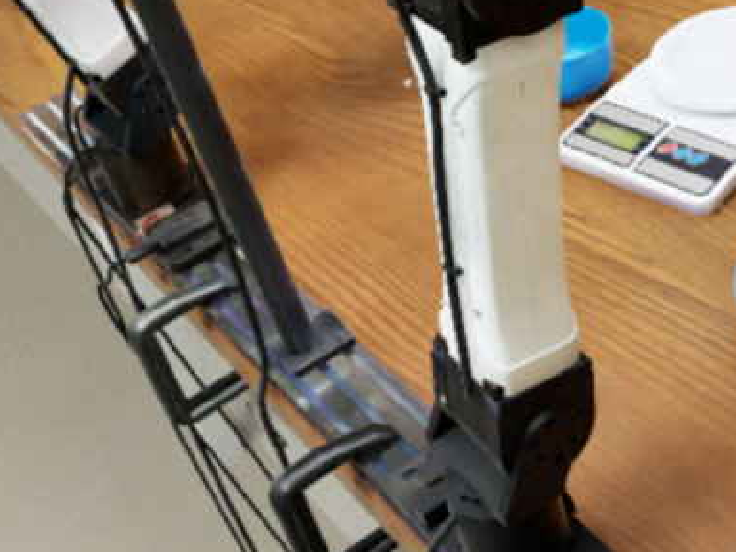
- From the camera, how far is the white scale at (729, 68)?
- Looks like 1102 mm.
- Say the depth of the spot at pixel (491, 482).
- The camera is 760 mm from the spot at pixel (491, 482).
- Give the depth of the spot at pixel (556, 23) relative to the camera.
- I'd say 611 mm.
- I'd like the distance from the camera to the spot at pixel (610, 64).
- That's 1178 mm.
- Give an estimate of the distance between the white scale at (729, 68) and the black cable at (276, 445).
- I'd say 459 mm.
